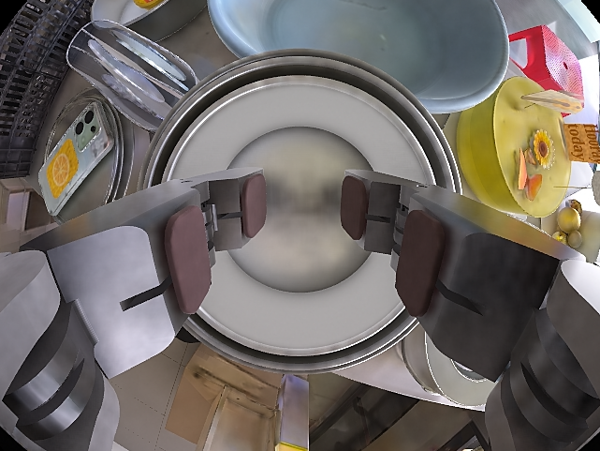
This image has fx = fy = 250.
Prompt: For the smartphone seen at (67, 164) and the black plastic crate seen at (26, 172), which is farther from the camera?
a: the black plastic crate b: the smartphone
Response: a

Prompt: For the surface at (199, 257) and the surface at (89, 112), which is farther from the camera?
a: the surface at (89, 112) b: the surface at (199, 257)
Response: a

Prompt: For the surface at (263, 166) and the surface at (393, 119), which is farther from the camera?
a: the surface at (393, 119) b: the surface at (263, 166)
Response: b

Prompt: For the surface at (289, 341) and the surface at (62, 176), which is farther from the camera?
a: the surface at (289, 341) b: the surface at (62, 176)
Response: b

